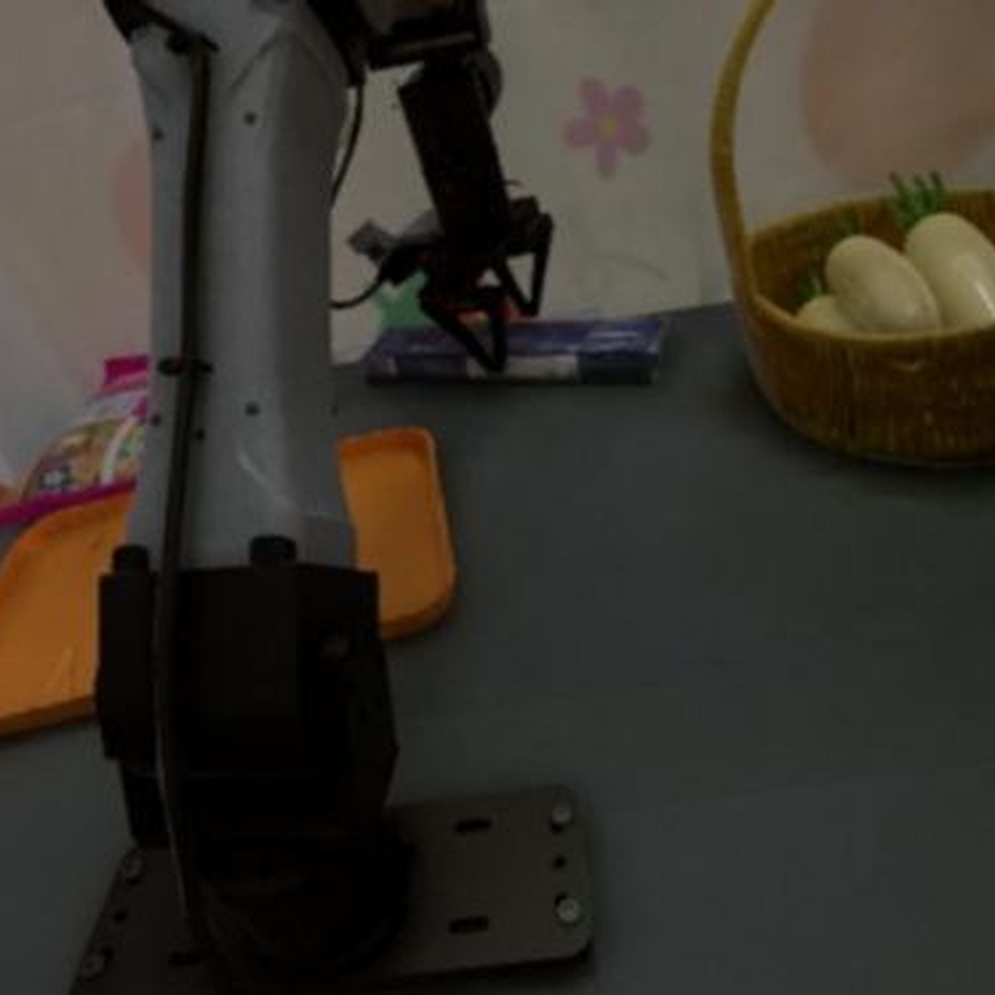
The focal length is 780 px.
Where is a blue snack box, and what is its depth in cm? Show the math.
Location: (430, 345)
Opposite edges: (365, 352), (668, 352)
Apparent size = 668 - 365 = 303 px
True size ≈ 26.5 cm
Depth = focal length · true size / apparent size = 780 · 26.5 / 303 = 68.2 cm
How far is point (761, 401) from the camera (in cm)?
56.3
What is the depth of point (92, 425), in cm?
65.6
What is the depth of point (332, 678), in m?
0.235
